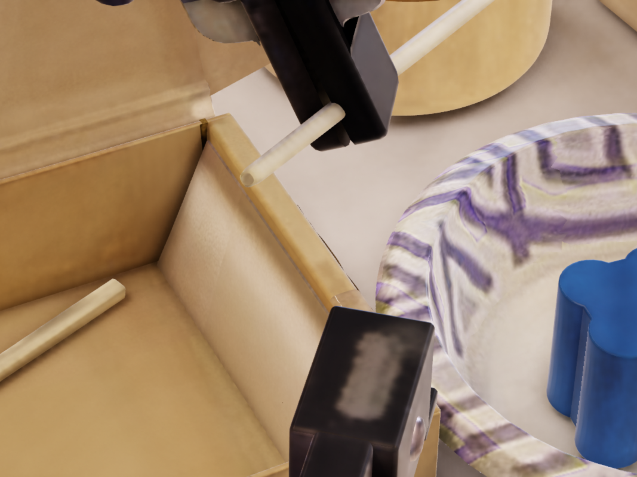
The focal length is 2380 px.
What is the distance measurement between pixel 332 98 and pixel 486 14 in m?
0.24

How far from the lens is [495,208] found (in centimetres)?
63.3

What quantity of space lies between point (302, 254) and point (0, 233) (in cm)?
8.3

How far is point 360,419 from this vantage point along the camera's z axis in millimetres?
354

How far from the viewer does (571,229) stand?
25.60 inches

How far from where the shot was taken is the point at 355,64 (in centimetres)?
44.1

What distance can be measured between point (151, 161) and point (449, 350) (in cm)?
9.4

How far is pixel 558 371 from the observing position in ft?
1.98

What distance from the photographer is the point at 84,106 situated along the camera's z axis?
61.9cm

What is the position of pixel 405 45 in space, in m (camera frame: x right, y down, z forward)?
(0.018, -0.040, 0.488)

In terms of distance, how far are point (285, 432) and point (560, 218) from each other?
10.4 centimetres

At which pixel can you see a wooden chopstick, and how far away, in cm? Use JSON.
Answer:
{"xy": [24, 356], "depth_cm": 61.7}

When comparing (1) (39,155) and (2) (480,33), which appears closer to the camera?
(1) (39,155)

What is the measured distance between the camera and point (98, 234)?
635 mm

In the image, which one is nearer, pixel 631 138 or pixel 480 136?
pixel 631 138

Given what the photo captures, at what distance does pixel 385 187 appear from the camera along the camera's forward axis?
68.1 cm

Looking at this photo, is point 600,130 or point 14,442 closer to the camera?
point 14,442

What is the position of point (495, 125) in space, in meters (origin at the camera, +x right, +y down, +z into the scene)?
(0.052, -0.033, 0.704)
